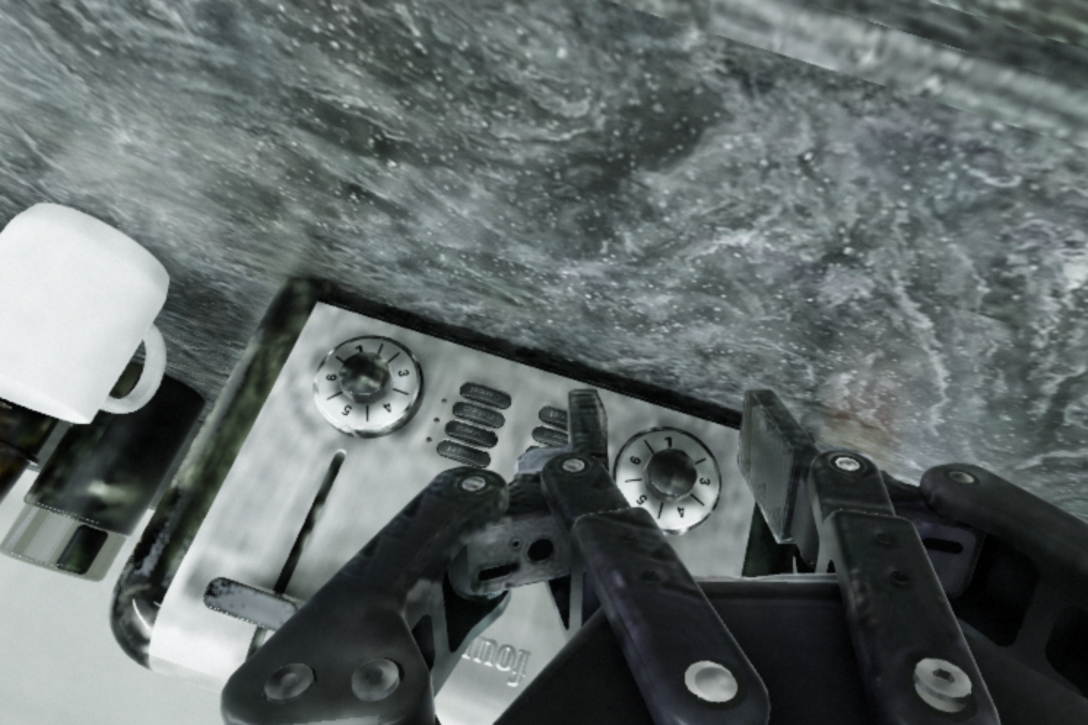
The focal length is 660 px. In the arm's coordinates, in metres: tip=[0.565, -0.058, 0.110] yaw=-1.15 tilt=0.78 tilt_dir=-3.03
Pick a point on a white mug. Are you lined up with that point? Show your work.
White mug: at (6, 335)
Where the gripper would land, going straight down: (723, 202)
Offset right in the image ≈ -0.293 m
Offset up in the image ≈ -0.110 m
Image right, in the arm's axes = (cos(yaw), sin(yaw)) = (cos(-1.15), sin(-1.15)) = (0.408, -0.913)
Image up, in the arm's axes = (-sin(yaw), cos(yaw)) = (0.913, 0.408)
Move = offset right × image right + offset up × image up = -0.293 × (0.408, -0.913) + (-0.110) × (0.913, 0.408) = (-0.220, 0.223) m
Target = tip + move = (0.565, -0.058) + (-0.220, 0.223) = (0.345, 0.165) m
Distance to move = √((-0.220)² + 0.223²) = 0.313 m
Lined up (within 0.02 m)? 0.313 ≥ 0.02, so no
